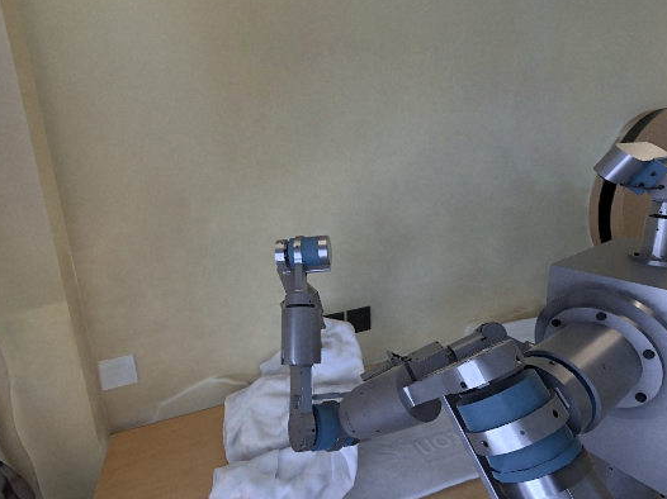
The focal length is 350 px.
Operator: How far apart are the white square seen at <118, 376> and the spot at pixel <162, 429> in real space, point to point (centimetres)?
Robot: About 20 cm.
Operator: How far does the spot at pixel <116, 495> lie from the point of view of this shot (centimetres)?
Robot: About 83 cm.
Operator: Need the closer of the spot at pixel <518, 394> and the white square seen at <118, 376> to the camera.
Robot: The spot at pixel <518, 394>.
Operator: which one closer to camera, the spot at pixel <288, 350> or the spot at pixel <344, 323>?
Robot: The spot at pixel <288, 350>.
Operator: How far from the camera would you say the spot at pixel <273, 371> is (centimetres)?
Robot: About 110 cm.
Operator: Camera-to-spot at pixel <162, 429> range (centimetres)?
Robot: About 103 cm.
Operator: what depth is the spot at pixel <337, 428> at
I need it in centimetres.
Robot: About 58 cm.
